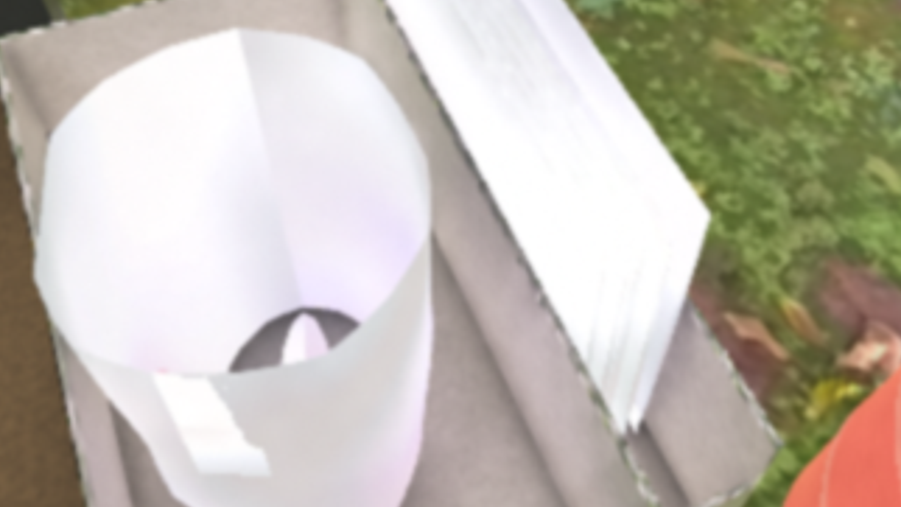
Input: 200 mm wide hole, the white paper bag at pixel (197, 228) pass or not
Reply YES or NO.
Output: YES.
